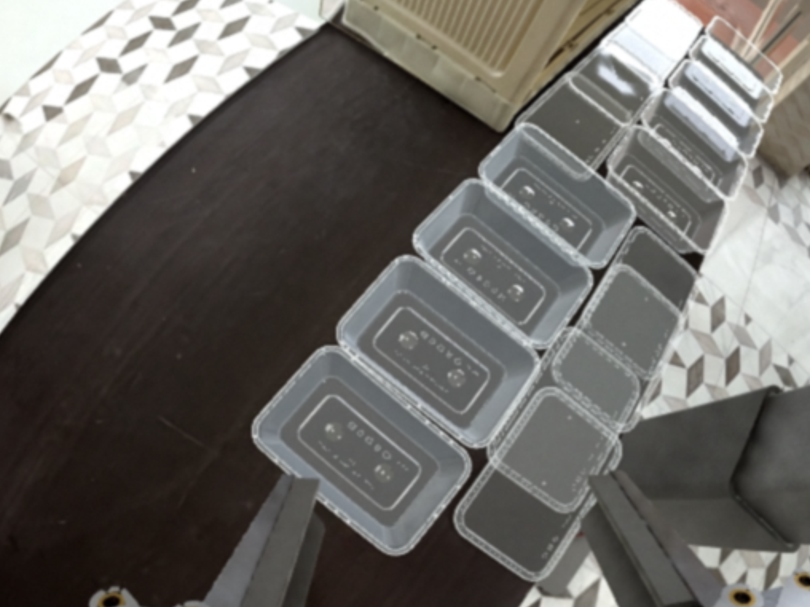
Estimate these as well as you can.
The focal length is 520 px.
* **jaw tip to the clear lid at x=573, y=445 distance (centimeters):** 37
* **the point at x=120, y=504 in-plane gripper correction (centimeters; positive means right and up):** [-29, -17]
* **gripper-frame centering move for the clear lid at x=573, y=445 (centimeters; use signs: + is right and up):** [15, -14]
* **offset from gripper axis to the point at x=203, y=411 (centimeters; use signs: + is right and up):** [-21, -9]
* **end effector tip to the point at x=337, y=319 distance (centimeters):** 35
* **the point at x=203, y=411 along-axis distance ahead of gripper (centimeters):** 28
